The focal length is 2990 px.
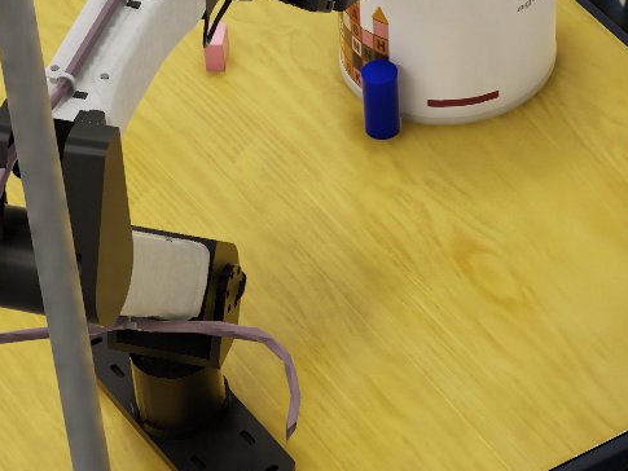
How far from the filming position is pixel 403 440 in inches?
81.81

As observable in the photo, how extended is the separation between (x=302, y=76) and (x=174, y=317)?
43.6 centimetres

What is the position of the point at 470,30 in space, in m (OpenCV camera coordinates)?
(0.118, -0.155, 2.253)

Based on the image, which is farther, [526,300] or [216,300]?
[526,300]

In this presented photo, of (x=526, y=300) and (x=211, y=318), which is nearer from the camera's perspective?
(x=211, y=318)

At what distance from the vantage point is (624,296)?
85.28 inches

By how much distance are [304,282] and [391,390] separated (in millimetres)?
128

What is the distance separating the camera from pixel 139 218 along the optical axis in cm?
226.1

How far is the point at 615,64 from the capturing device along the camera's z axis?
2.355 metres

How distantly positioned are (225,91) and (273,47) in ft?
0.208

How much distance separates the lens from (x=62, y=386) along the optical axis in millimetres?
1698

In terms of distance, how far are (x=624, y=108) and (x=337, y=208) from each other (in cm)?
24.4

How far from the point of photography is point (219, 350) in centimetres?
202.8

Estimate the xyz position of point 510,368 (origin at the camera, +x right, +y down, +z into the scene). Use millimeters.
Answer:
(140, 94, 2122)

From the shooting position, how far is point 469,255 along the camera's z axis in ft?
7.244

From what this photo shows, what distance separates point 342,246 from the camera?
2.224 metres

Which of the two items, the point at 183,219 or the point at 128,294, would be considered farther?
the point at 183,219
